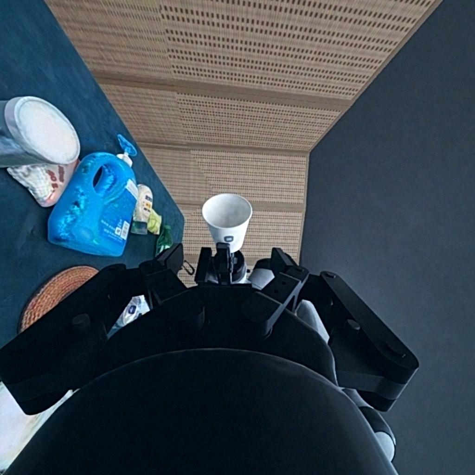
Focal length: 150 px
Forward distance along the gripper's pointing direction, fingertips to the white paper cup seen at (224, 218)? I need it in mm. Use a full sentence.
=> The forward offset of the white paper cup seen at (224, 218) from the gripper's fingertips along the approach axis is 132 millimetres.
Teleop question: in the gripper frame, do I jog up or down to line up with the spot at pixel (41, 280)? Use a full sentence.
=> To aim directly at the spot at pixel (41, 280), the end effector must shift, in its own frame, down.
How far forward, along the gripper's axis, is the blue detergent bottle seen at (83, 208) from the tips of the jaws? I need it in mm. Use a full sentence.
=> The axial distance from the jaws to the blue detergent bottle seen at (83, 208) is 131 millimetres.
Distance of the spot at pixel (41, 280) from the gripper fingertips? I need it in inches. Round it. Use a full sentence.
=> The gap between the jaw tips and the spot at pixel (41, 280) is about 14 inches.
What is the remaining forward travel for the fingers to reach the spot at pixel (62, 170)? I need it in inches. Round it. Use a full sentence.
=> The remaining forward travel before the fingers are even with the spot at pixel (62, 170) is 6 inches.
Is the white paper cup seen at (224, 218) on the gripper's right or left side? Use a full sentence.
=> The side of the gripper that the white paper cup seen at (224, 218) is on is the left.
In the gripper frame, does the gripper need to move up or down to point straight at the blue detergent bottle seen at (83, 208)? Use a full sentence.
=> For pointing at the blue detergent bottle seen at (83, 208), the required vertical shift in the gripper's own frame is up.
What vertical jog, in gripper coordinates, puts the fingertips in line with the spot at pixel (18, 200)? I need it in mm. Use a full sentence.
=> The up/down move of the end effector in its own frame that lines it up with the spot at pixel (18, 200) is 42 millimetres up.
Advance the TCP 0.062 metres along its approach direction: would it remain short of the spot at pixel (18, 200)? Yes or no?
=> Yes.
